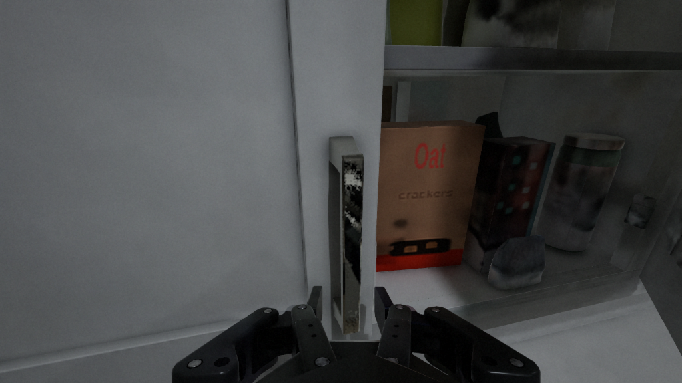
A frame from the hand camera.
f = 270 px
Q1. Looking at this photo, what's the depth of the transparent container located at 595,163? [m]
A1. Roughly 0.34 metres.

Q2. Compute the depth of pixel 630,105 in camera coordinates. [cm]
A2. Roughly 35 centimetres.

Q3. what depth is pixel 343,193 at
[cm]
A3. Roughly 16 centimetres.

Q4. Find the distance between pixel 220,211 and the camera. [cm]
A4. Roughly 19 centimetres.

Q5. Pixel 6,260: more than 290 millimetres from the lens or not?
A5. No.

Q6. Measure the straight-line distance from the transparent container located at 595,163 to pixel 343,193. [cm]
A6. Roughly 37 centimetres.

